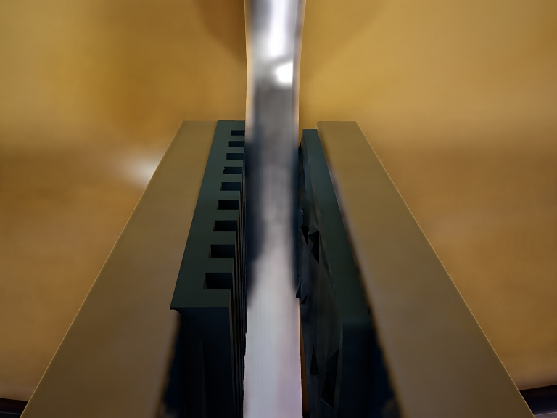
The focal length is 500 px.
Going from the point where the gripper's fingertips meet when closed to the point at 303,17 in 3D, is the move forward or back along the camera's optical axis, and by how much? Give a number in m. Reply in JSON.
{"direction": "back", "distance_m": 0.018}

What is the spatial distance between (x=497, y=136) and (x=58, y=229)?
3.43 inches

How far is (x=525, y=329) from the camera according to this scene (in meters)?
0.090

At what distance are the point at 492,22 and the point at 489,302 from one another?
0.169 ft

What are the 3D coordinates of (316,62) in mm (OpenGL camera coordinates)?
(8, 29, -100)

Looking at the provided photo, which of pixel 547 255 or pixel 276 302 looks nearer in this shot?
pixel 276 302

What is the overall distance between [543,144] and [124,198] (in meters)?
0.083

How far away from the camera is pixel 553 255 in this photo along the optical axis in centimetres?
9.3

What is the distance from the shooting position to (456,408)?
27 mm

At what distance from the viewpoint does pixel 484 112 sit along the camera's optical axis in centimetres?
9.7

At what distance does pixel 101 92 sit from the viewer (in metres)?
0.097

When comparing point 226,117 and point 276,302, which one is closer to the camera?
point 276,302

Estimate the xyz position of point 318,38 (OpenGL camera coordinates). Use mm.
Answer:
(8, 33, -97)

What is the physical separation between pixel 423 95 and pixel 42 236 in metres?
0.079

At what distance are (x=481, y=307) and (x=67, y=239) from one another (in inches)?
3.17

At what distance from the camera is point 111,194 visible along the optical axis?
0.102 m

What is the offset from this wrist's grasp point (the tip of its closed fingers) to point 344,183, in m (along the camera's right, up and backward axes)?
(0.008, 0.001, 0.023)

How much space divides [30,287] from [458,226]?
0.083m

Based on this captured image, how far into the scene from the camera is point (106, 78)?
3.77 inches

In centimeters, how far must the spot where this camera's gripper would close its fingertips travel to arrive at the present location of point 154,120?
3.9

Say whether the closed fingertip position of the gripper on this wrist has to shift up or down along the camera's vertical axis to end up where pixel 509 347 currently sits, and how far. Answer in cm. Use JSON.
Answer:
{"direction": "down", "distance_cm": 2.6}

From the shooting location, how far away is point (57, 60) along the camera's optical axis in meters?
0.092

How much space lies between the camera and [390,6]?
0.093 m

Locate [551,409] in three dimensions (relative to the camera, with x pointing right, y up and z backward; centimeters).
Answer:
(4.6, -3.4, -8.5)
